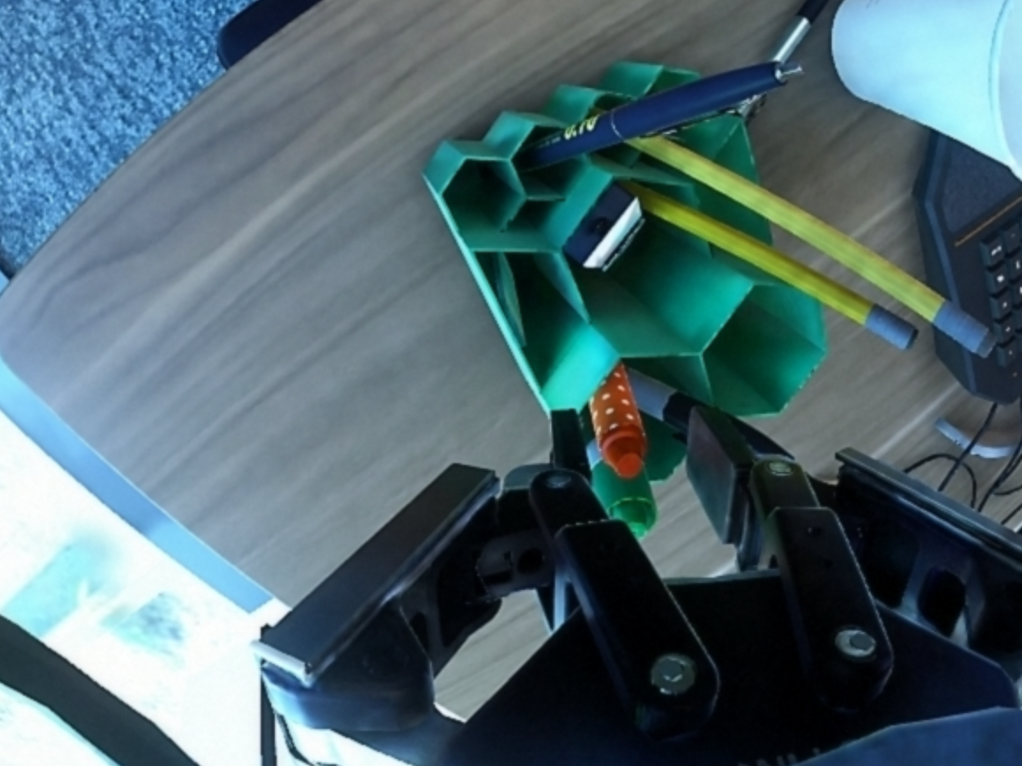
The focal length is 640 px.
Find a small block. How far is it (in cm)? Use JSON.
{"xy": [605, 247], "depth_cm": 19.1}
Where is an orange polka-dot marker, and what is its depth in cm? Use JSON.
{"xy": [614, 414], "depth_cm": 18.5}
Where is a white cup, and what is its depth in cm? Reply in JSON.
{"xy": [978, 78], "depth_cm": 16.7}
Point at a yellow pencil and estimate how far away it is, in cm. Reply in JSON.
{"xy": [931, 307], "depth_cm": 14.5}
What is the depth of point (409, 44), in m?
0.211
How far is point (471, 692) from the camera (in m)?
0.406
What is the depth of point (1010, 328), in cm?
31.8
